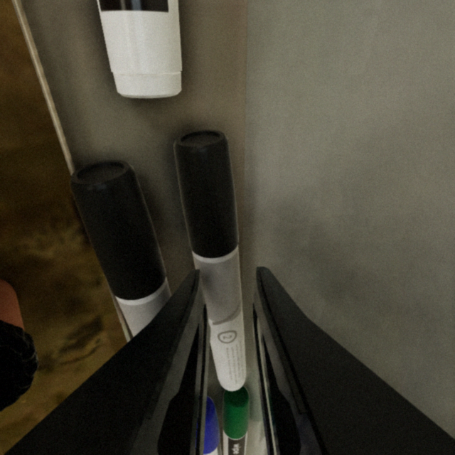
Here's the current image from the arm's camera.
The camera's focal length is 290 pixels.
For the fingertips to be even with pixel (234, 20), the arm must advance 27 millimetres.
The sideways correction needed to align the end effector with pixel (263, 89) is 11 millimetres right.
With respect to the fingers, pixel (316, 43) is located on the right.
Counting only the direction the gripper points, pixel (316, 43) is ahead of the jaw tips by 5 millimetres.
